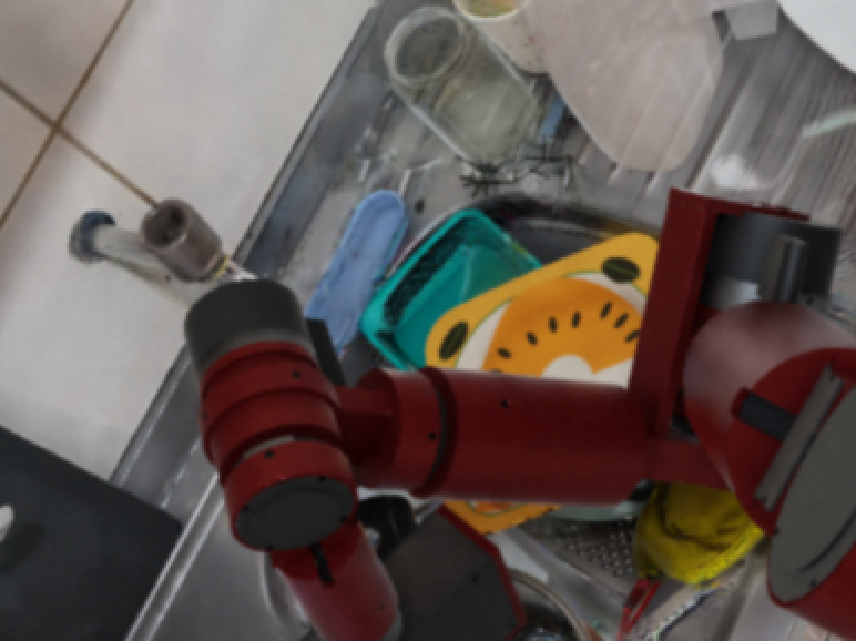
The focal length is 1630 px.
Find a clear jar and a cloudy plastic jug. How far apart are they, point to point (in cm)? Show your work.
Clear jar: at (418, 54), depth ~ 130.1 cm
Cloudy plastic jug: at (617, 9), depth ~ 109.6 cm
Difference in the image plane ~ 14.3 cm
Depth difference = 130.1 - 109.6 = 20.5 cm
Straight-line distance = sqrt(difference in the image plane**2 + depth difference**2) = sqrt(14.3**2 + 20.5**2) = 25.0 cm
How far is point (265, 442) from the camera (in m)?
0.701
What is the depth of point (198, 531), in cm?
129.4
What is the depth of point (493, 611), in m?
0.853
